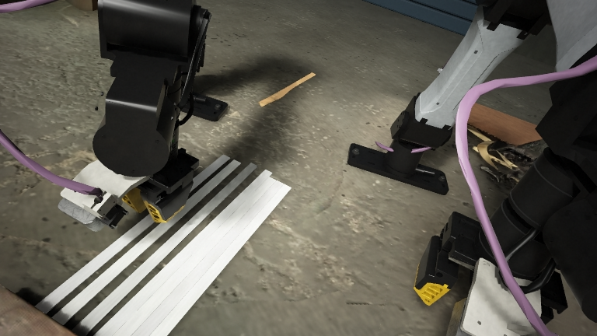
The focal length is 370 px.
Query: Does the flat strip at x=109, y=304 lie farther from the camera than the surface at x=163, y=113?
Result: Yes.
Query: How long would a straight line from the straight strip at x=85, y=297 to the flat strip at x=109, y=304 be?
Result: Approx. 2.5 cm.
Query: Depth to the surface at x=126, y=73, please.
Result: Approx. 30.1 cm.
